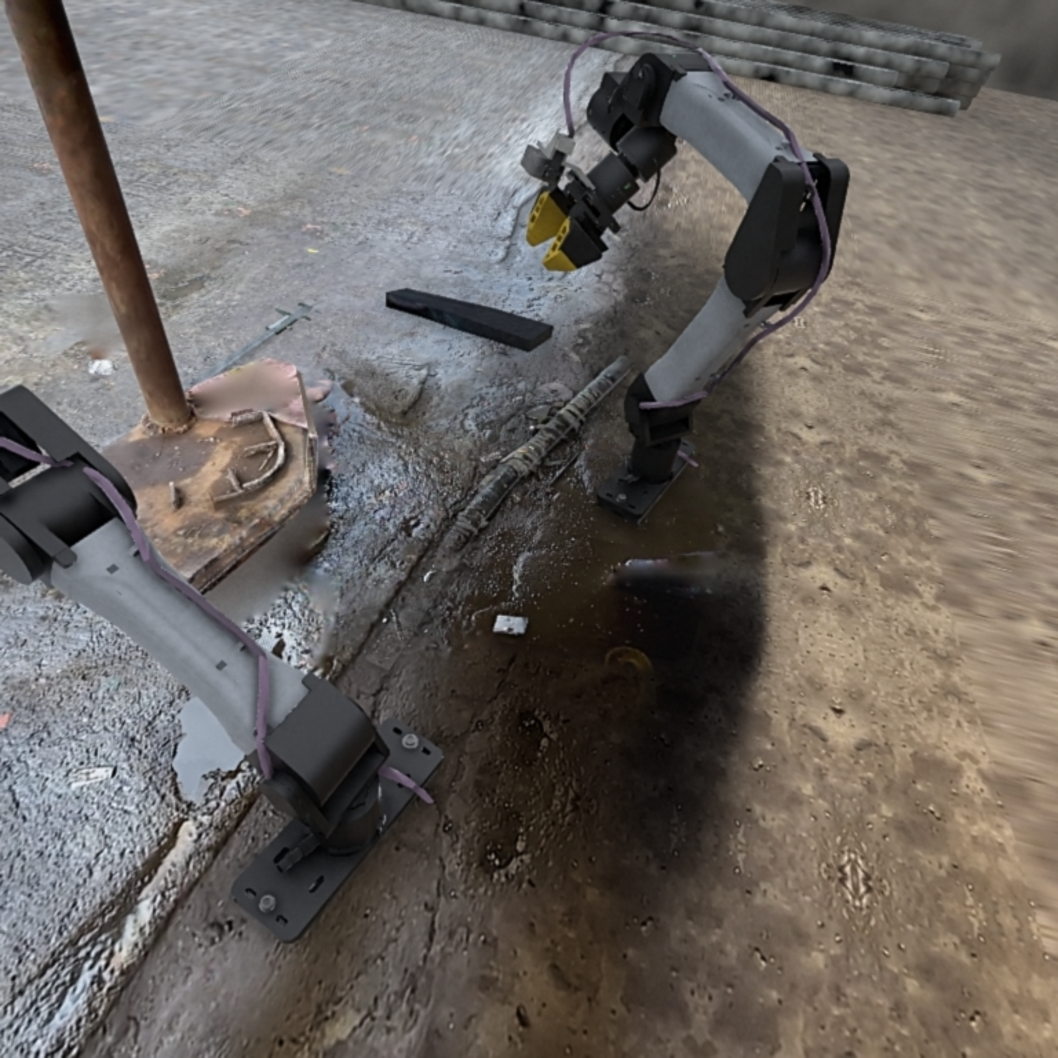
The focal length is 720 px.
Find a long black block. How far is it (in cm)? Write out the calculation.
Position in the image: (433, 307)
Edge pixels: (385, 292), (546, 340)
Size in pixels = √((546 - 385)² + (340 - 292)²) = 168 px
Real size ≈ 30.4 cm
Distance from the camera = focal length × real size / size in pixels = 720 × 30.4 / 168 = 130.3 cm
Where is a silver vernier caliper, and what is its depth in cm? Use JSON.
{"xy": [289, 320], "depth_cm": 122.4}
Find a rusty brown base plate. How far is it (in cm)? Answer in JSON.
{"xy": [215, 433], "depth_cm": 86.8}
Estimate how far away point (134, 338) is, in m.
0.783
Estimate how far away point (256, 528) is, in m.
0.774
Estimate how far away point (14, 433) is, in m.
0.544
